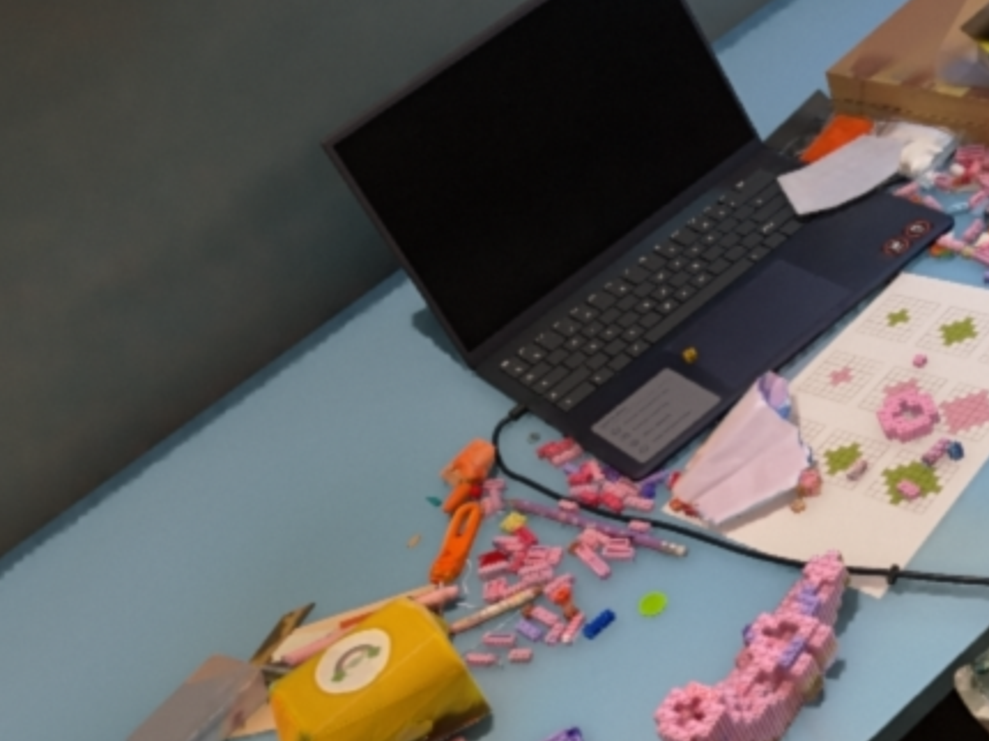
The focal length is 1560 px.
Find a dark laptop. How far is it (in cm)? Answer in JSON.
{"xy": [573, 286], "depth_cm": 130.6}
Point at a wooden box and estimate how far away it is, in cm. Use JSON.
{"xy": [916, 86], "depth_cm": 128.5}
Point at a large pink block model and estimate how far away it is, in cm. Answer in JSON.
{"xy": [771, 696], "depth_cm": 90.0}
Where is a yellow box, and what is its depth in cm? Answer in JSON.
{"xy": [410, 668], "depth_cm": 95.2}
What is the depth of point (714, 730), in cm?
85.8
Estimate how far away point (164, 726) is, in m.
1.060
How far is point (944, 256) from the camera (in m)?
1.186
